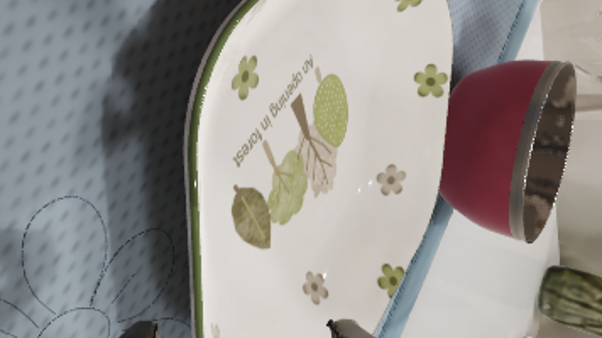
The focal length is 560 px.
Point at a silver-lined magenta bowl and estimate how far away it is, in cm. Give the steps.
Position in the image: (511, 100)
Edge pixels: (497, 232), (516, 61)
Apparent span = √((516 − 497)² + (232 − 61)²) = 172 px
Actual span ≈ 10.8 cm
Distance from the camera = focal length × actual span / apparent span = 560 × 10.8 / 172 = 35.2 cm
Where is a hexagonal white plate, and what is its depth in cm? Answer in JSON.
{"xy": [330, 228], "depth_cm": 27.6}
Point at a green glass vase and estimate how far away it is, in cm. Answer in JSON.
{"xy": [579, 310], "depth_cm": 81.1}
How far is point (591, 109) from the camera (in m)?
0.782
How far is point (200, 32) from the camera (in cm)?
19.0
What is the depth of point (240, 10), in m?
0.155
